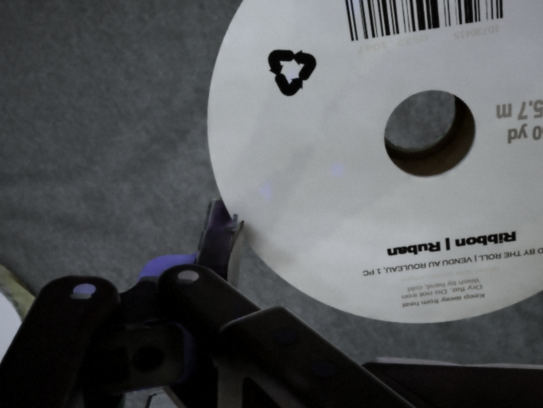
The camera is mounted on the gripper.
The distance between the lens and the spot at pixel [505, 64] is 12 cm.
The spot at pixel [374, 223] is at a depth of 14 cm.
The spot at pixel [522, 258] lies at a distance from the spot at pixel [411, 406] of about 8 cm.
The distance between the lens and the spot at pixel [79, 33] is 29 cm.
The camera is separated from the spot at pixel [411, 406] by 8 cm.
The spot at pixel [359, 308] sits 15 cm from the camera.
